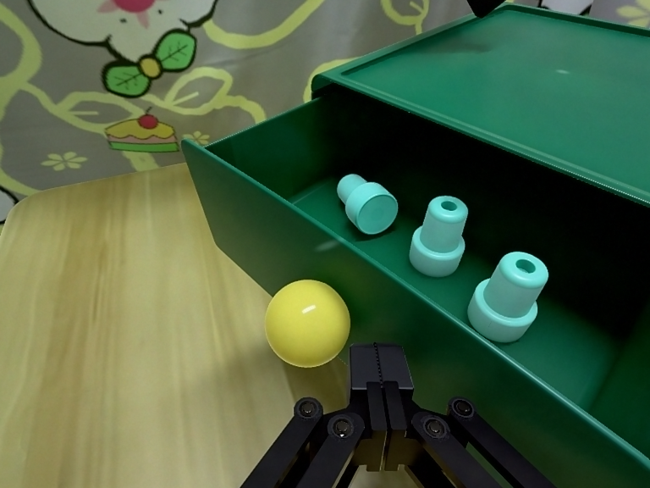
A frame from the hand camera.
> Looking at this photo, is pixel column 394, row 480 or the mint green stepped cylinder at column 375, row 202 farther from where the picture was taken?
Pixel column 394, row 480
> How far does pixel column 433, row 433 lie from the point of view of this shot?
8.9 cm
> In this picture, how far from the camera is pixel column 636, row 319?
17.1 cm
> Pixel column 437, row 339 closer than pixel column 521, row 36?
Yep
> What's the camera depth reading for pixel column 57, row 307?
37.5 cm
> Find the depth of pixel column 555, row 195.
24.1 cm
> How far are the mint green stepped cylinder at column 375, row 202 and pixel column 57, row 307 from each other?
35.5 cm
